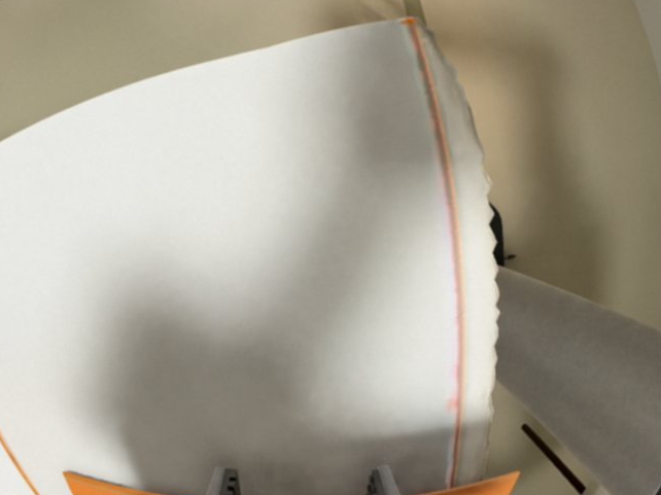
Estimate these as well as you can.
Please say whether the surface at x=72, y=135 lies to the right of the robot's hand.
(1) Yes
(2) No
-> 2
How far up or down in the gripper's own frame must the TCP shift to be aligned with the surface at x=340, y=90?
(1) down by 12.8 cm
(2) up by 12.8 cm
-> 2
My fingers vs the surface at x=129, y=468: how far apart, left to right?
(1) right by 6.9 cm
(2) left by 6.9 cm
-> 2
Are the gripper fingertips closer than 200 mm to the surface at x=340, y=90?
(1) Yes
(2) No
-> 1
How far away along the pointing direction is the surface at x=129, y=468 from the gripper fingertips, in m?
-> 0.008 m
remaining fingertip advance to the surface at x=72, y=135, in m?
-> 0.011 m
